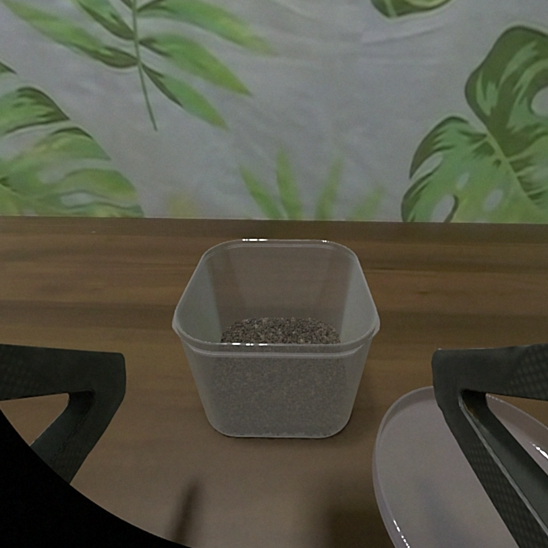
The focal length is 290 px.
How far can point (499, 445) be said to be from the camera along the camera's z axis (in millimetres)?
62

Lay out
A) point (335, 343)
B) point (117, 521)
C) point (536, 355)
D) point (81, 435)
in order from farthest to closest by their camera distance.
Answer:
point (335, 343), point (81, 435), point (536, 355), point (117, 521)

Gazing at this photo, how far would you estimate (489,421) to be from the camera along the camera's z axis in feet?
0.22

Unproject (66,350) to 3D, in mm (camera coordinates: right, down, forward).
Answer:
(-46, 18, 67)

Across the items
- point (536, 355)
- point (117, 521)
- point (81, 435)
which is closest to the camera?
point (117, 521)

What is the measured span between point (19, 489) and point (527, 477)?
82mm

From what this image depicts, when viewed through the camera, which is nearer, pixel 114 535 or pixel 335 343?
pixel 114 535

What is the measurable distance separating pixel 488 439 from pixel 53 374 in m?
0.10

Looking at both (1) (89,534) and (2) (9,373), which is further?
(2) (9,373)

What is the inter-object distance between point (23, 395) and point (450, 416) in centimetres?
9.8

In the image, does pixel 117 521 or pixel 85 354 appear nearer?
pixel 117 521

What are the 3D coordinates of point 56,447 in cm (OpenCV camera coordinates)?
(-4.8, 3.9, 6.6)

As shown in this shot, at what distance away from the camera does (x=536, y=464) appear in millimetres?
58

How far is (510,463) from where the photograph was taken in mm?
58

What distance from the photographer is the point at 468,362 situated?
0.224ft

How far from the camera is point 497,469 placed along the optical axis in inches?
2.29

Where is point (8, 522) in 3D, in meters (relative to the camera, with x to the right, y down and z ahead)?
(-0.012, 0.011, 0.013)

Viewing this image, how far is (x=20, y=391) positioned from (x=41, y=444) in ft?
0.07

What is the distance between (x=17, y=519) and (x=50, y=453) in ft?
0.23

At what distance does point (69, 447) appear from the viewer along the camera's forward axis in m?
0.07

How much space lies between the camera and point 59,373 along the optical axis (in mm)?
65

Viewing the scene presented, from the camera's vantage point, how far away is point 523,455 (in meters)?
0.06
